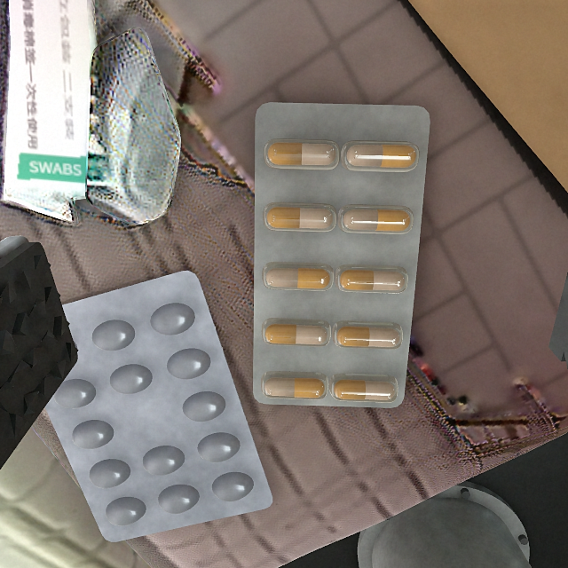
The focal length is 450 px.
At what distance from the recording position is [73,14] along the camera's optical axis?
13.5 centimetres

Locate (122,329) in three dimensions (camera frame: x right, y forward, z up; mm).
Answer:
(-57, 157, -16)

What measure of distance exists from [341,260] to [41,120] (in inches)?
4.20

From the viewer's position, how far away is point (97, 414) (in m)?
0.168

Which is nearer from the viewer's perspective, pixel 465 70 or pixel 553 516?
pixel 465 70

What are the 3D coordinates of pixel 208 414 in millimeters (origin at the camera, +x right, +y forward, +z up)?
(-28, 162, -47)

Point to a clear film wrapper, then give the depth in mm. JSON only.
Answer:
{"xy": [123, 115], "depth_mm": 140}

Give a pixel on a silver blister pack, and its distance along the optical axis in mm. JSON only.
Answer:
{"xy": [129, 380], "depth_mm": 160}

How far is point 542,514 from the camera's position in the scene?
1.836 ft

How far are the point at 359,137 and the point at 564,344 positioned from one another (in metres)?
0.093

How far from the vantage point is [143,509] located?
0.176 meters

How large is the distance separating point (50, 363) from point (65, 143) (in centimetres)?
10.1

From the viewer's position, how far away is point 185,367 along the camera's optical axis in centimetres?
15.8

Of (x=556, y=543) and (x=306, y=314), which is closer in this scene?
(x=306, y=314)

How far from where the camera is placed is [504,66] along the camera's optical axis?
0.386 ft

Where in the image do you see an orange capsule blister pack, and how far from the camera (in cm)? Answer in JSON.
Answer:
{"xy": [340, 261], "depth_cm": 15.1}

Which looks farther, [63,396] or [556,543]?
[556,543]

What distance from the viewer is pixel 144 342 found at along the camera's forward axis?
161 millimetres

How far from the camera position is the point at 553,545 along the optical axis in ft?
1.868

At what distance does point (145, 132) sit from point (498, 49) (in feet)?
0.338
